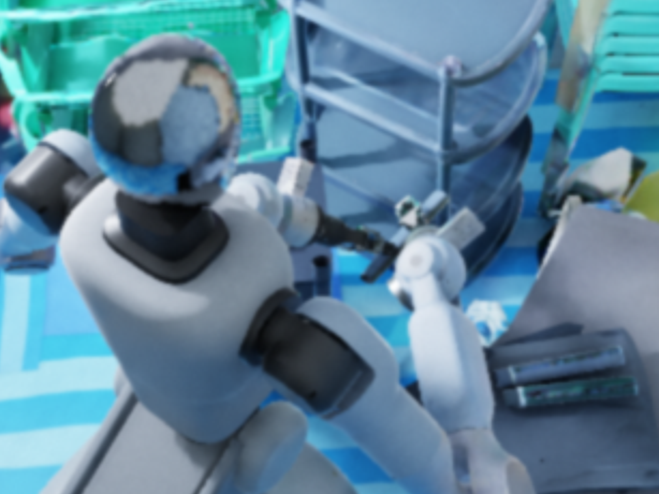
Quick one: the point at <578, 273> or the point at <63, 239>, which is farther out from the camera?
Probably the point at <578, 273>.
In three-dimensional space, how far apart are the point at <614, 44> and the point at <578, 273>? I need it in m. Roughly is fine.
Close to 0.4 m.
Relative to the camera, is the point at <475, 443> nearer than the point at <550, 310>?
yes
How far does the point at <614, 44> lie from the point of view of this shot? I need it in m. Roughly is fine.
Somewhere near 2.4 m.
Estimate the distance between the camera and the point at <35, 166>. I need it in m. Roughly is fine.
I'd say 1.6 m.
